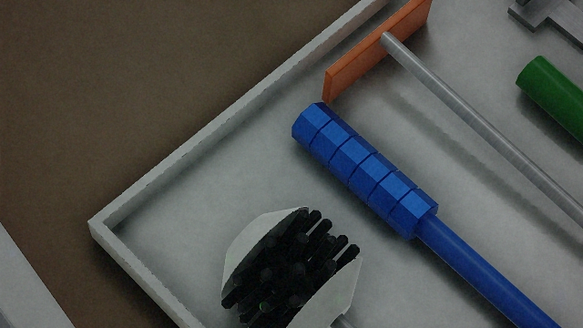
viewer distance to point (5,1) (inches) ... 20
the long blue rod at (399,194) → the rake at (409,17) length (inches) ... 3
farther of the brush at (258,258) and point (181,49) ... point (181,49)
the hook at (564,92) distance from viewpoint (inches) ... 18
